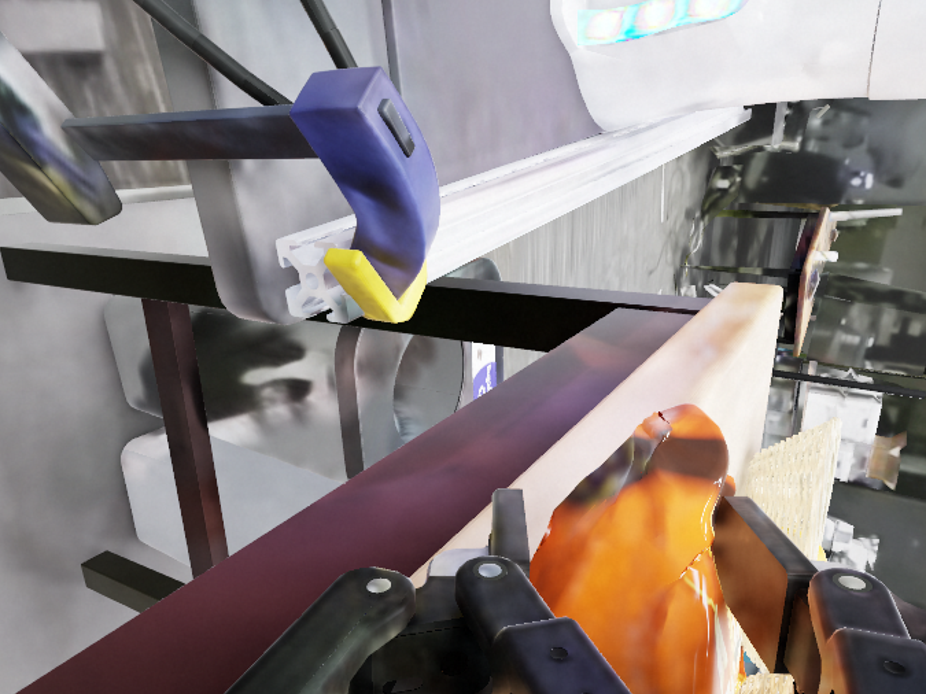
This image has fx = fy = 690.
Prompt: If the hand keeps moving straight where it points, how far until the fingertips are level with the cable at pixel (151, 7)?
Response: 3.5 cm

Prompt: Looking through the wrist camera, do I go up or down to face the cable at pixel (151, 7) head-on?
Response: Up

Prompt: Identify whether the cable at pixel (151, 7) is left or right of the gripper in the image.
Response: Left

